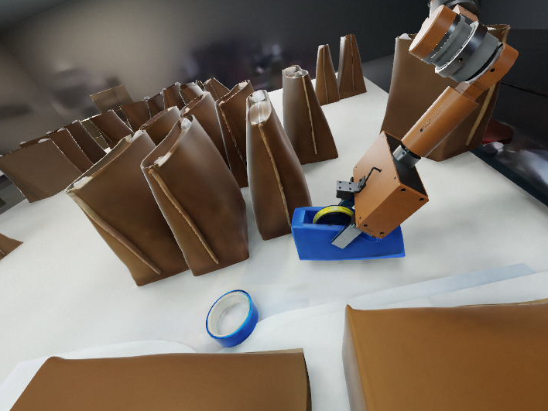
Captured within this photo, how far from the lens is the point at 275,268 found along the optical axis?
1.731 feet

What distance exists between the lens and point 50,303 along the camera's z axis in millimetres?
662

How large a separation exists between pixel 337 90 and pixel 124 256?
1323 mm

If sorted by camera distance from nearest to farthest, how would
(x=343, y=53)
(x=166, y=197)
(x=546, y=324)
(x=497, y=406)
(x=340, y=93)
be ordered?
(x=497, y=406)
(x=546, y=324)
(x=166, y=197)
(x=343, y=53)
(x=340, y=93)

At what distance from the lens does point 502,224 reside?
0.445 metres

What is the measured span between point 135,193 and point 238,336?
344 mm

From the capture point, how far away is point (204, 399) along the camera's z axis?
26.0 cm

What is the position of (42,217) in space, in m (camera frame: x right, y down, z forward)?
(-1.155, 0.061, 1.236)

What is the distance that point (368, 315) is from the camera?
24.5 centimetres

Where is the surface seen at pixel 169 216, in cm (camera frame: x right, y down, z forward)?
(-19.0, 2.0, 44.5)

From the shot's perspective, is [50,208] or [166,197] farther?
[50,208]

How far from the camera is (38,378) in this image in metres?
0.275

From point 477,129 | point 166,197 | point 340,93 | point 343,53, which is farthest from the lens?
point 340,93

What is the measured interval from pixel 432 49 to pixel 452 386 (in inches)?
12.28

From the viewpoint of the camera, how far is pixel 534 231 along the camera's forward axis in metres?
0.415

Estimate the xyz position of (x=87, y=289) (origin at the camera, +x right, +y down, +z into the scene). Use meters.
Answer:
(-0.501, 0.225, 0.666)

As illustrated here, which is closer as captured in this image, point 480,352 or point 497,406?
point 497,406

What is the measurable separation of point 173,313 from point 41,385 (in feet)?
0.812

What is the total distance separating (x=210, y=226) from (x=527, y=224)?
59.9 cm

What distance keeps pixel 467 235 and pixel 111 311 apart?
30.86 inches

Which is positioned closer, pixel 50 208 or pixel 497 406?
pixel 497 406

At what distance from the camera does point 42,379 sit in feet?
0.900

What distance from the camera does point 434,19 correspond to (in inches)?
8.99
